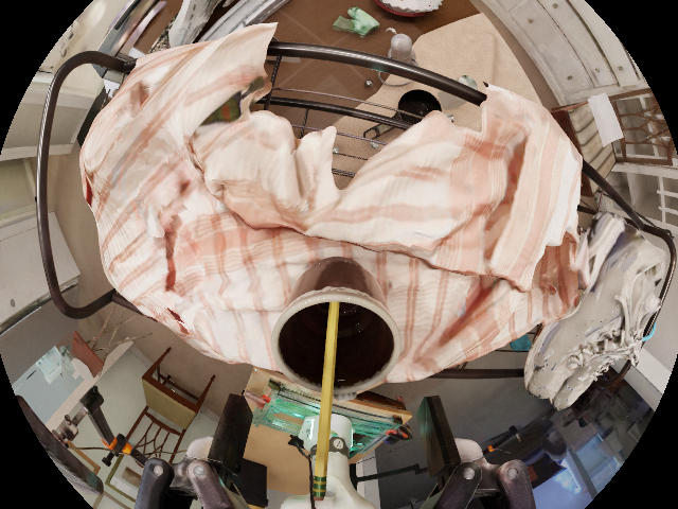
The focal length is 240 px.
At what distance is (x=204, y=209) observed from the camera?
0.18 m

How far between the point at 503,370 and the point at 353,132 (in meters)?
0.49

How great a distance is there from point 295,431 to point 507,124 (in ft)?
3.26

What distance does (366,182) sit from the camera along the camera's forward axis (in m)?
0.15

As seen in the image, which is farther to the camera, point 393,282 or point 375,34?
point 375,34

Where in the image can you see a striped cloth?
[447,202]

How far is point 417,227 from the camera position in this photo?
0.525 ft

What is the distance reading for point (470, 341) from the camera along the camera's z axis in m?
0.19

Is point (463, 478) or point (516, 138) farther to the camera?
point (516, 138)

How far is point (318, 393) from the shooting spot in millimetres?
668

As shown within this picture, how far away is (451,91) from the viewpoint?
0.517 ft

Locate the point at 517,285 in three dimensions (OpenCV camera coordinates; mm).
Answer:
(157, 28, 173)

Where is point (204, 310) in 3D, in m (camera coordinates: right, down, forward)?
(-0.130, 0.054, 0.208)

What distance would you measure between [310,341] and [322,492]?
11.2 centimetres

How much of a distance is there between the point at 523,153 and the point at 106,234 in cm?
38.7

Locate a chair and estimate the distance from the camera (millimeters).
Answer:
[177,408], 1232 millimeters

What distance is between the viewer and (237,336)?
0.696ft

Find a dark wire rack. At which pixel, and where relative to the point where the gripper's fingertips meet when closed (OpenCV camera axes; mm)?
(458, 88), offset (102, -208, 41)

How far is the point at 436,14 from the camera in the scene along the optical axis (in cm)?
34.8

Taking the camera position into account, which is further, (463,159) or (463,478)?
(463,159)
